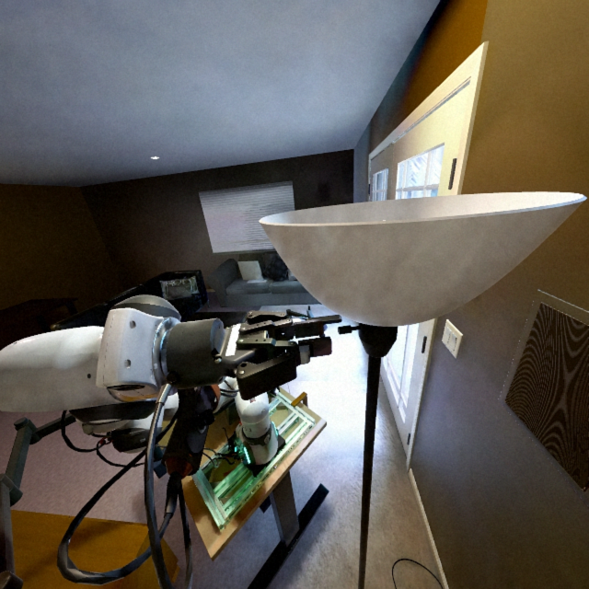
- distance camera the floor lamp located at (411, 268)
- ~13.0 cm.
- What's the camera depth reading for the point at (441, 548)?
- ~107.1 cm.
- Could you estimate how far the point at (413, 409) is from the camera?
- ~137.2 cm.
- Along the viewing direction, how far away is the patio door located at (387, 160)?
- ~171.7 cm.
- What distance separates the point at (354, 550) from the camera?
- ~118.9 cm.
- What's the straight distance from the patio door located at (387, 160) over to the point at (479, 30)?
- ~107.1 cm.
- How far into the scene is the point at (417, 297), counting from the camera?
- ~15.1 cm.
- Looking at this photo, what's the depth of the point at (422, 547)?
- ~117.7 cm.
